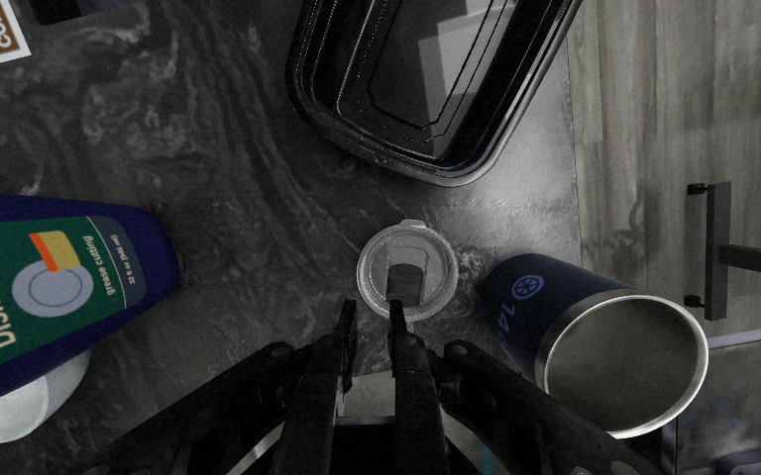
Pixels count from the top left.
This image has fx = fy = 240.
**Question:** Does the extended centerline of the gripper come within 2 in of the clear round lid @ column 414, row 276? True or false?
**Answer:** true

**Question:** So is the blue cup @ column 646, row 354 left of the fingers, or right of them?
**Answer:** right

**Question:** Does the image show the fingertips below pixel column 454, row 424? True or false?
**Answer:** false

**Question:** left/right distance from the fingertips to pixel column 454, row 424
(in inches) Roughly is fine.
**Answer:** 5 right

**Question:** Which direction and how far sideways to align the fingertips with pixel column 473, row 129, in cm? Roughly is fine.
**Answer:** 8 right

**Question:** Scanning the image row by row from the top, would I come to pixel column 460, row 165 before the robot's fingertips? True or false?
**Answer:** true

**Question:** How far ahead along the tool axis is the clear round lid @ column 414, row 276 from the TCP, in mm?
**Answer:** 75

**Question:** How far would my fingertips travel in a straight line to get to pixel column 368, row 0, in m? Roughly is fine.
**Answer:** 0.24

